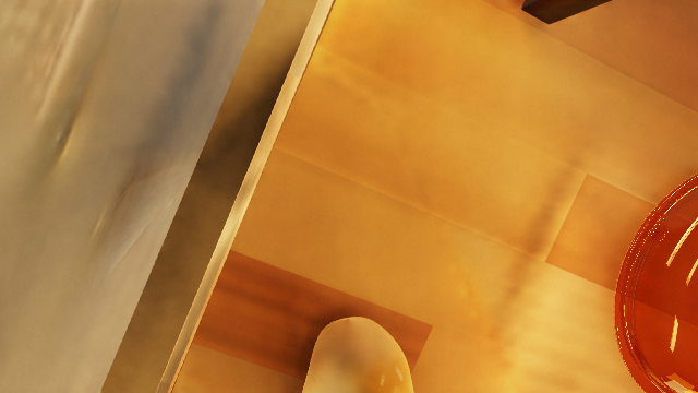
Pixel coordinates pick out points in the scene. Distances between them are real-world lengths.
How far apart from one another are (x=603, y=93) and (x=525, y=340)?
3.06 inches

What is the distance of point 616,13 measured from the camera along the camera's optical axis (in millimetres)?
149

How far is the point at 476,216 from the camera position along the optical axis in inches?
6.02

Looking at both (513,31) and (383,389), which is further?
(513,31)

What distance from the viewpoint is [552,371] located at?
0.165 metres

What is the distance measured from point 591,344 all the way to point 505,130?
0.075 metres

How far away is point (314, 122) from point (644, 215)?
10.5 cm

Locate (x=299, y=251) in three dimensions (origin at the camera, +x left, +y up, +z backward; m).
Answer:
(0.014, -0.016, -0.147)

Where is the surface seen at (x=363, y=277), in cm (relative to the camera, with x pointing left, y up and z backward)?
(-0.4, -2.4, -15.1)

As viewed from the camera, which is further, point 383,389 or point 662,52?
point 662,52

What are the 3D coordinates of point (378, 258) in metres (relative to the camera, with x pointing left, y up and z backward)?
(-0.009, -0.018, -0.151)

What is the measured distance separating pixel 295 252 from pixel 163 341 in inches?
24.38

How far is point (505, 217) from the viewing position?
0.506 feet

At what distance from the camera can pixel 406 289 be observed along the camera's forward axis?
0.153 meters

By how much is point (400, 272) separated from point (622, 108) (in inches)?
3.21

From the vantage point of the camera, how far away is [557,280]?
16.0cm

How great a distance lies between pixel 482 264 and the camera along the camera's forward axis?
0.155 metres

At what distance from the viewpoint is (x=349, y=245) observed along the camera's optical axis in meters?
0.149

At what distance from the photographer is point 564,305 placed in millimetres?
161

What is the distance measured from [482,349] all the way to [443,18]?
99 mm
